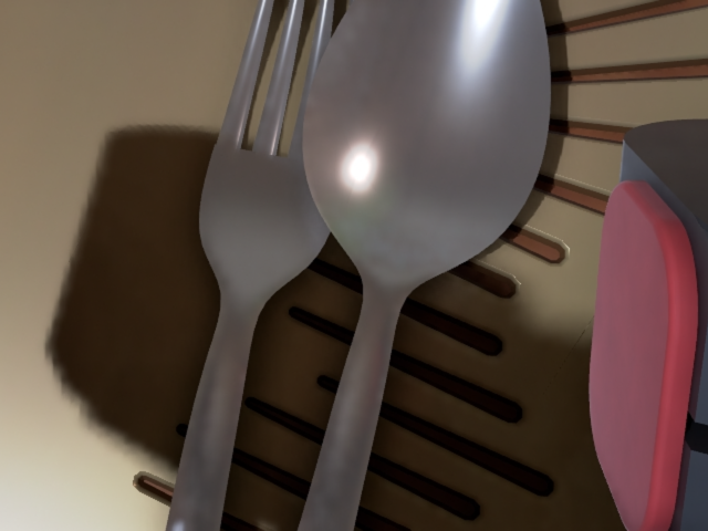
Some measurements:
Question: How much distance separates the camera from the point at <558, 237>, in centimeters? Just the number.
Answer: 19

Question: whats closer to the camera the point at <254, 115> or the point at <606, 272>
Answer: point at <606, 272>

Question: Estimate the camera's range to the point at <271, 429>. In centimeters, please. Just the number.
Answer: 18

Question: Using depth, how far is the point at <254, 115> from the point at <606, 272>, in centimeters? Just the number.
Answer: 9

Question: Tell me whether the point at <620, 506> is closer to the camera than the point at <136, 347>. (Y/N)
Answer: Y

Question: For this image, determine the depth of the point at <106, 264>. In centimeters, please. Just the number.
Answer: 19

